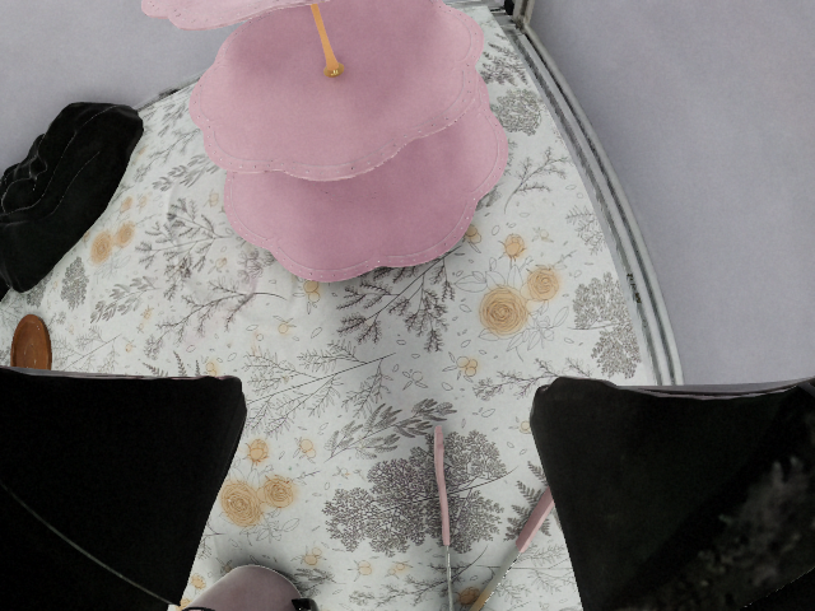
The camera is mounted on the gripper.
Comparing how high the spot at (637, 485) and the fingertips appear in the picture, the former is lower.
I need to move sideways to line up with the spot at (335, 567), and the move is 5.5 centimeters left.
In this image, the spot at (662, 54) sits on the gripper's right.
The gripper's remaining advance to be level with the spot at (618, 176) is 31.6 centimeters.
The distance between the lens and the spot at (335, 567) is 26.6 centimeters.
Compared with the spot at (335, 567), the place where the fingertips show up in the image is higher.
